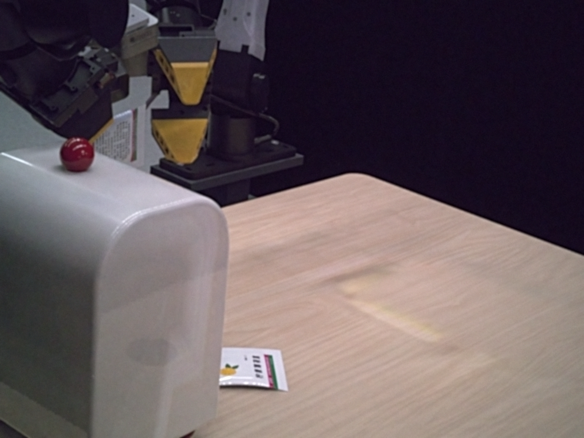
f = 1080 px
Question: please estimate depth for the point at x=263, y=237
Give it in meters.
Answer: 1.25

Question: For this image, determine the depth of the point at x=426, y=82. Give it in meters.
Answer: 2.43

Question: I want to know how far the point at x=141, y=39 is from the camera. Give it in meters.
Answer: 0.91

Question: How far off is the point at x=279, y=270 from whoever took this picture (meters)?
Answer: 1.17

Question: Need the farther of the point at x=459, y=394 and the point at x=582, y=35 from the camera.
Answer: point at x=582, y=35

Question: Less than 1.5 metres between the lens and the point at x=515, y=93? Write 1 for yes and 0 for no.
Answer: 0

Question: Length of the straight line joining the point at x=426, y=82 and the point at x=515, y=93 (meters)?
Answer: 0.25

